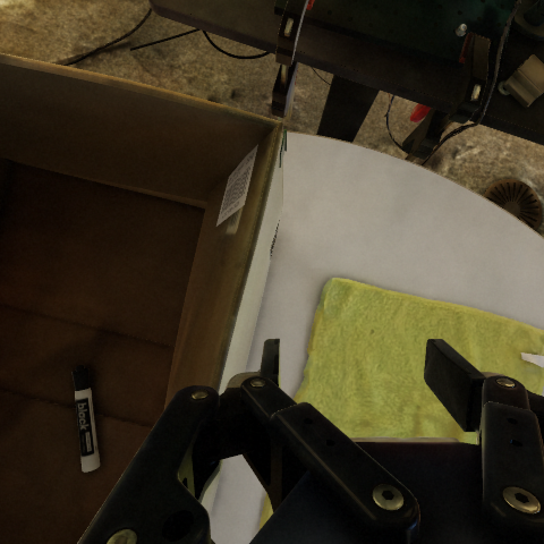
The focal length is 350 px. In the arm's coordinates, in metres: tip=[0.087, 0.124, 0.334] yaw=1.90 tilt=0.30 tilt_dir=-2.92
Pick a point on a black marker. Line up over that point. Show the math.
Black marker: at (86, 404)
Where the gripper would land: (298, 322)
Offset right in the picture ~ -0.250 m
Offset up in the picture ~ -0.095 m
Picture right, in the arm's axes = (cos(yaw), sin(yaw)) = (cos(1.90), sin(1.90)) = (-0.323, 0.946)
Picture up, in the arm's axes = (-sin(yaw), cos(yaw)) = (-0.946, -0.323)
Move = offset right * picture right + offset up * picture up = -0.250 * (-0.323, 0.946) + (-0.095) * (-0.946, -0.323) = (0.171, -0.206) m
Target = tip + move = (0.087, 0.124) + (0.171, -0.206) = (0.258, -0.082) m
Distance to move = sqrt(0.171**2 + (-0.206)**2) = 0.268 m
Lined up before the move (within 0.02 m)? 0.268 >= 0.02, so no
